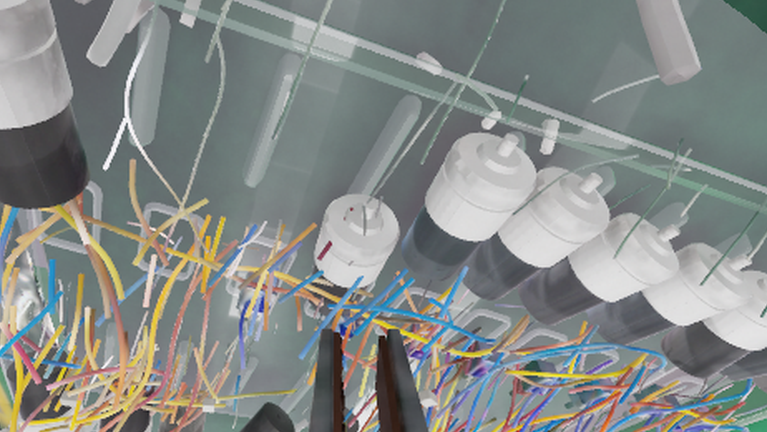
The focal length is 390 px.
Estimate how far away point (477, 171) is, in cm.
11.2
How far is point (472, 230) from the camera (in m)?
0.124
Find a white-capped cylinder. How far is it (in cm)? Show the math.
Pixel: (449, 211)
Opposite edges: (434, 177), (496, 232)
Apparent size = √((496 − 434)² + (232 − 177)²) = 83 px
True size ≈ 2.6 cm
Depth = focal length × true size ÷ apparent size = 390 × 2.6 ÷ 83 = 12.2 cm
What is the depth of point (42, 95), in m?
0.083
